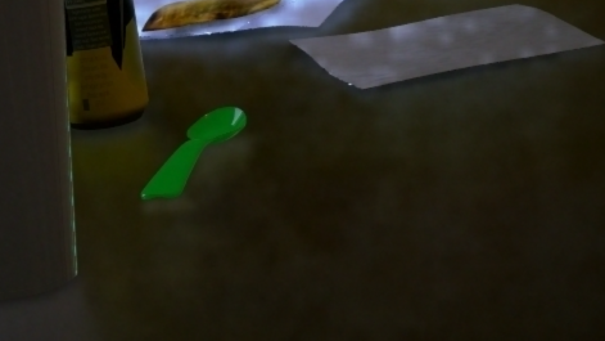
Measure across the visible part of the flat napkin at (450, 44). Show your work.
True span ≈ 16.6 cm
Edge pixels: (321, 65), (571, 25)
Apparent span = √((571 - 321)² + (65 - 25)²) = 253 px
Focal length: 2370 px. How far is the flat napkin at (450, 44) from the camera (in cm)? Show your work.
Distance = focal length · true span / apparent span = 2370 · 16.6 / 253 = 155.5 cm
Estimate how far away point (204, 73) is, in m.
1.594
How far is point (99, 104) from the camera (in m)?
1.467
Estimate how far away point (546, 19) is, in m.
1.574
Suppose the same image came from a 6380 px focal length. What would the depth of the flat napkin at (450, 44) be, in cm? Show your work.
Distance = focal length · true span / apparent span = 6380 · 16.6 / 253 = 418.6 cm
